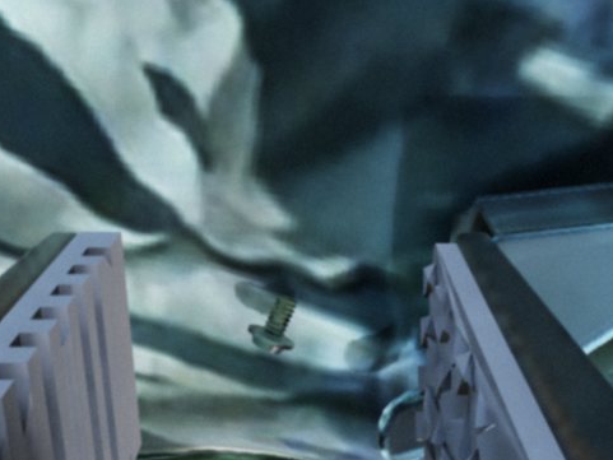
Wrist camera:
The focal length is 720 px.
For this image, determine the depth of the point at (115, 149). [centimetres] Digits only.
14.0
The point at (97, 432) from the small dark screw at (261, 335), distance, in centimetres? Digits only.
7.9
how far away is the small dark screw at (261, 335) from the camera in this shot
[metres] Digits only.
0.141
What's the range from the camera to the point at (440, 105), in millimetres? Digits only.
134
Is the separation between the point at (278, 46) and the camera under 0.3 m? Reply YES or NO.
YES
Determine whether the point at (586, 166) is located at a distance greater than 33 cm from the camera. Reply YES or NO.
NO
